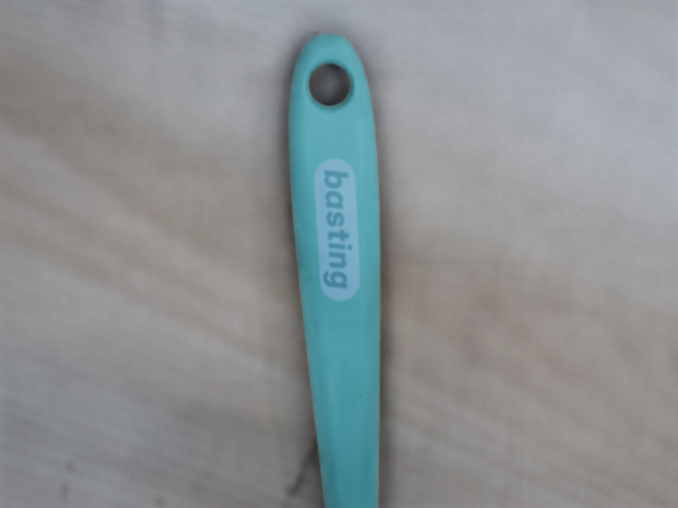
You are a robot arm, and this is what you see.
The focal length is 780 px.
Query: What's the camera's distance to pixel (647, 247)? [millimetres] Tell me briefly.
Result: 144 mm.
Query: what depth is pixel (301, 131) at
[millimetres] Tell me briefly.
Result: Its depth is about 129 mm.
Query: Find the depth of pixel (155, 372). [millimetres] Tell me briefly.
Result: It's about 148 mm away.
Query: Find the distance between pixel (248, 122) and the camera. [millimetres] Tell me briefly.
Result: I'd say 136 mm.
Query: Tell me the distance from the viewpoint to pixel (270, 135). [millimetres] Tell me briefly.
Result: I'd say 137 mm.
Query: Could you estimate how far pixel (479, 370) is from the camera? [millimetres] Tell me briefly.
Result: 150 mm from the camera.
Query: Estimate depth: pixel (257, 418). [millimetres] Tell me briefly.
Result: It's roughly 152 mm from the lens.
